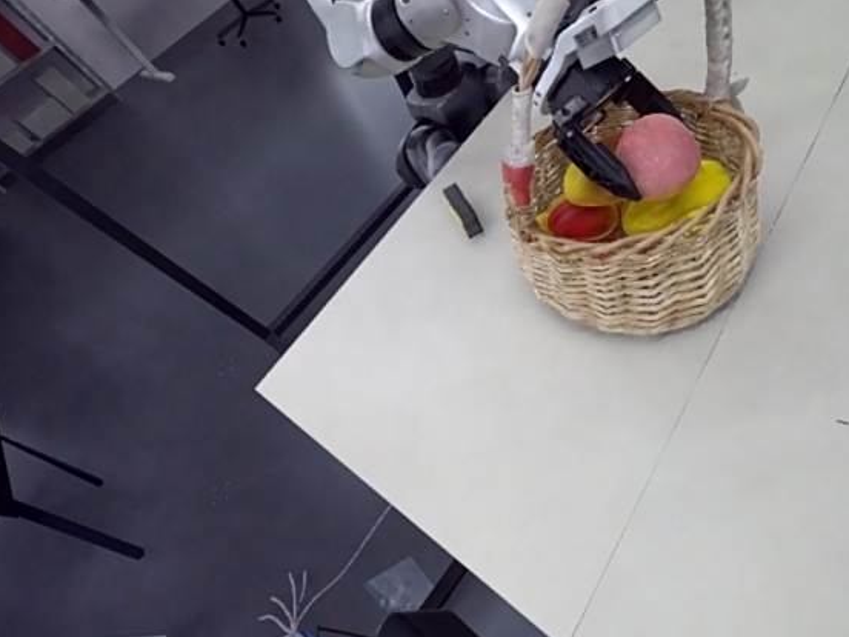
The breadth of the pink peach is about 2.1 inches.
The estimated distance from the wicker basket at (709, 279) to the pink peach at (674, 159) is 3.7 inches.
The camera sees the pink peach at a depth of 12.2 inches.
